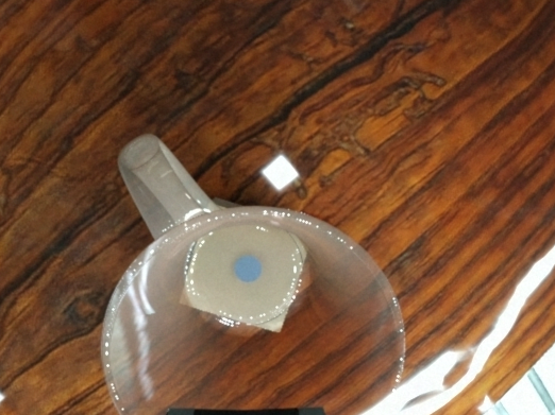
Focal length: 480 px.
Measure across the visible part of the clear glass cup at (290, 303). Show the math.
Actual size ≈ 8.3 cm
Edges: (116, 288), (400, 314)
Apparent size = √((400 - 116)² + (314 - 288)²) = 285 px
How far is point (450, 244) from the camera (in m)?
0.323
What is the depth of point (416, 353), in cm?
33.4
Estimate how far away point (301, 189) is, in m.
0.315
